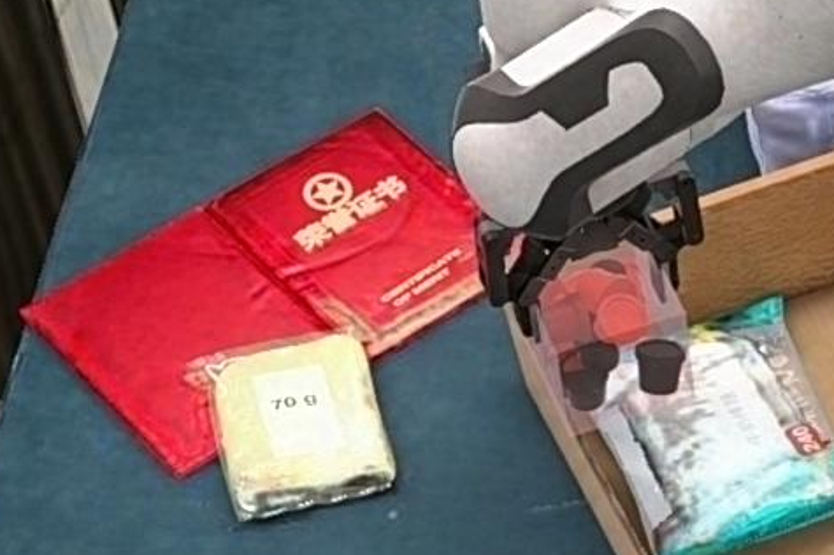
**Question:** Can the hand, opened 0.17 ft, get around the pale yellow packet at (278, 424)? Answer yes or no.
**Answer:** no

